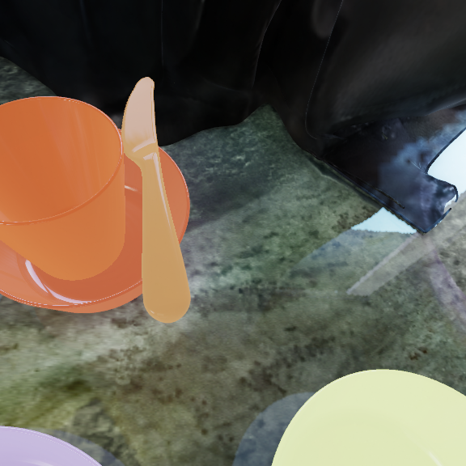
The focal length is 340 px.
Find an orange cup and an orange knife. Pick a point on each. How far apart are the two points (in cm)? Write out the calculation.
Orange cup: at (69, 168), depth ≈ 20.8 cm
Orange knife: at (169, 285), depth ≈ 15.7 cm
Difference in the image plane ≈ 9.2 cm
Depth difference = 20.8 − 15.7 = 5.1 cm
Distance = √(difference in the image plane² + depth difference²) = √(9.2² + 5.1²) = 10.5 cm
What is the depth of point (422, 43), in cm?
23.5
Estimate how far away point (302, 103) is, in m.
0.279
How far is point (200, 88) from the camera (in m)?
0.294
